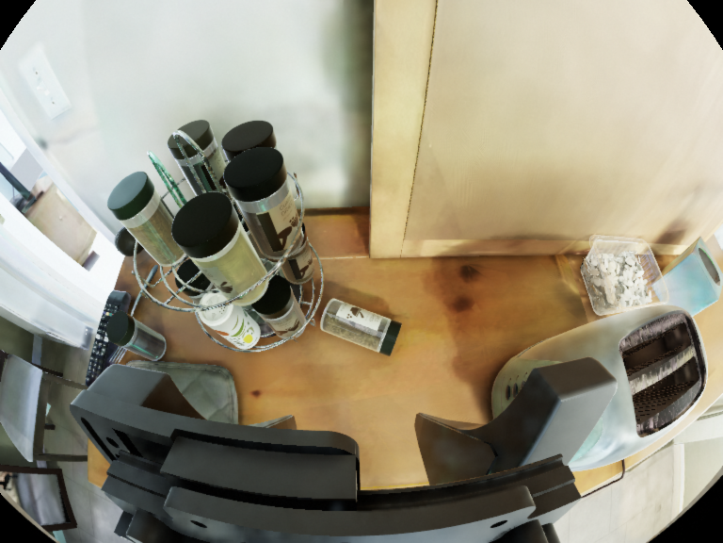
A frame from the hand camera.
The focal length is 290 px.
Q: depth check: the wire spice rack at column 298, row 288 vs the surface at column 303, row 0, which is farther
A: the wire spice rack at column 298, row 288
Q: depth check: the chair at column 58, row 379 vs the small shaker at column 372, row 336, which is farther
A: the chair
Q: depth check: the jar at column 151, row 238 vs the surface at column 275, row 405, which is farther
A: the surface at column 275, row 405
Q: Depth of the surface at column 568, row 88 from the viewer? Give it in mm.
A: 187 millimeters
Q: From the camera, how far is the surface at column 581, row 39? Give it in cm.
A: 14.2 centimeters
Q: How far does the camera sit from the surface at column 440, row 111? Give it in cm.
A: 22.7 centimeters
